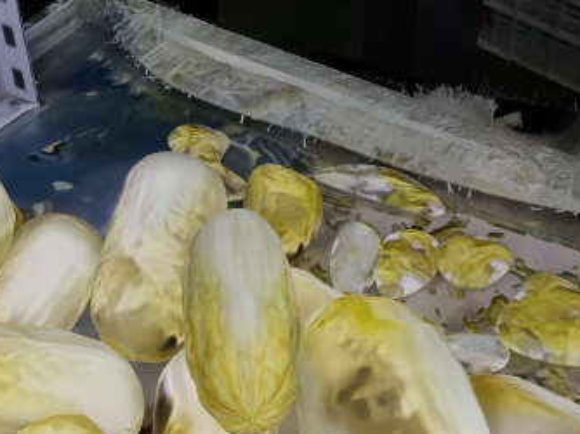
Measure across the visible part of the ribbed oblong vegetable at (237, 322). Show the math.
Physical span ≈ 6.0 cm
Edges: (184, 322), (300, 322)
Apparent span = 300 - 184 = 116 px
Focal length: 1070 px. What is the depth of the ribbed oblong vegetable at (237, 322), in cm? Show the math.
Depth = focal length * physical span / apparent span = 1070 * 6.0 / 116 = 55.3 cm
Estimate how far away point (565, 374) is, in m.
0.66
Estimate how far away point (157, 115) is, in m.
0.83
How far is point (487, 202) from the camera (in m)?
0.77
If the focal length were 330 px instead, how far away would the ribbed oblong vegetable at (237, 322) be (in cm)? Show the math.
Depth = focal length * physical span / apparent span = 330 * 6.0 / 116 = 17.1 cm
